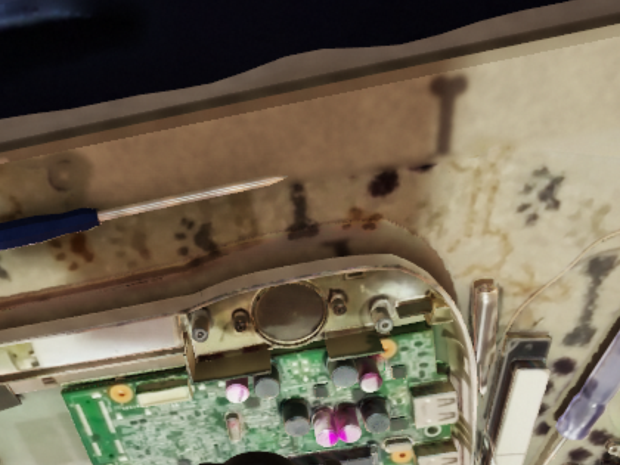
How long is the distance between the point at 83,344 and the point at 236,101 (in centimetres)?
8.5

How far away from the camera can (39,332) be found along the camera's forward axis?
0.156 meters

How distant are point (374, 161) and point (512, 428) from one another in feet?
0.360

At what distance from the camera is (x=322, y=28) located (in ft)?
0.720

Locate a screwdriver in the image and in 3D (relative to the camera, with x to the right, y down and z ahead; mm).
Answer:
(2, 236), at (-88, 1, 151)

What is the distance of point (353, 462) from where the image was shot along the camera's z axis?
19.1cm

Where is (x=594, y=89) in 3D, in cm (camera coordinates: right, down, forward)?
(7.2, -3.6, 16.4)

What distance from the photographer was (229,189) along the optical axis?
0.159m

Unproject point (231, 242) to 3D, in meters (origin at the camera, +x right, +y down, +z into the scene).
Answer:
(-0.024, 0.003, 0.169)

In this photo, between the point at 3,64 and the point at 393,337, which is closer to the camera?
the point at 393,337

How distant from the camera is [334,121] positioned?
0.158m

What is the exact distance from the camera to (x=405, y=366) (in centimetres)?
18.4

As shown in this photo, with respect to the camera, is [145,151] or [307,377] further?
[307,377]

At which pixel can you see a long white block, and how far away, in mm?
(527, 369), 192 mm

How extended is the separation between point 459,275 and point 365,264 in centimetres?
4.0

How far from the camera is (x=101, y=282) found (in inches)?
6.66

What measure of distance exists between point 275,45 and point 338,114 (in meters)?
0.076

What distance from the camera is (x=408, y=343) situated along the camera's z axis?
7.10 inches

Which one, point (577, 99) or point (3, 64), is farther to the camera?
point (3, 64)
